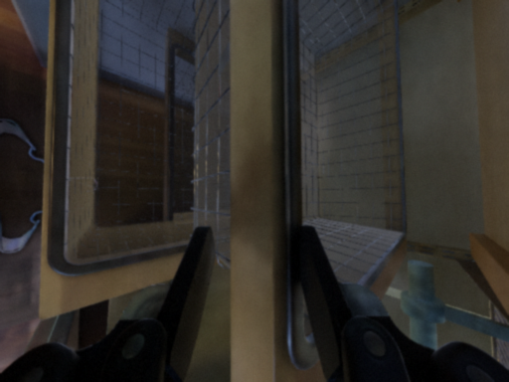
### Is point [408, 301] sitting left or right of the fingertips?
right

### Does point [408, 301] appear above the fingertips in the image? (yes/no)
no

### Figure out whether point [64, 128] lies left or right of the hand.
left

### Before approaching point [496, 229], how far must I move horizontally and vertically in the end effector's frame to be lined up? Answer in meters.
right by 0.392 meters and down by 0.128 meters

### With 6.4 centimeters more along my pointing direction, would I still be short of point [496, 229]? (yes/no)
yes

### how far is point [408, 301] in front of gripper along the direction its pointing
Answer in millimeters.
49 millimeters

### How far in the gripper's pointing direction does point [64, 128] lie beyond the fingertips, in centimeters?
12.8 centimeters

